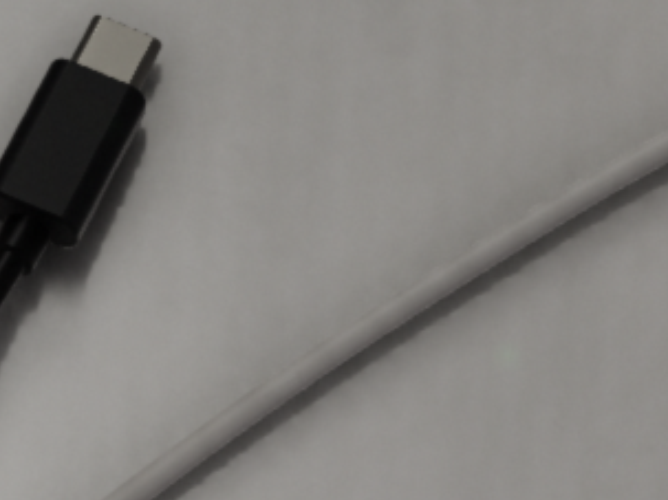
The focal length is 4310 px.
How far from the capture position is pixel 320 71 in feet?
1.551

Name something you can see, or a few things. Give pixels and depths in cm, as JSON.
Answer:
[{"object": "black usb cable", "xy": [84, 155], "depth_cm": 45.9}]

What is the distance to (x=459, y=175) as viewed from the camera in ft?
1.539

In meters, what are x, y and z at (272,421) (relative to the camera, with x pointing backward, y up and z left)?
(-0.456, -0.018, 0.007)

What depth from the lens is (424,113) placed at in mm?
472

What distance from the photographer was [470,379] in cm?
46.0

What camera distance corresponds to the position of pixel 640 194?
0.470 metres

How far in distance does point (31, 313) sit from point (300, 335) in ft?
0.094

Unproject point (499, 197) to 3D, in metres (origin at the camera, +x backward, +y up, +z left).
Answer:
(-0.468, 0.006, -0.018)

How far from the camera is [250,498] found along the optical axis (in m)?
0.453

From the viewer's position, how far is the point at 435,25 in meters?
0.476

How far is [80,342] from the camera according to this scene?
18.04 inches

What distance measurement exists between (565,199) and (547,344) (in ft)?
0.052

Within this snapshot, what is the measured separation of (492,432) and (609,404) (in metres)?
0.013
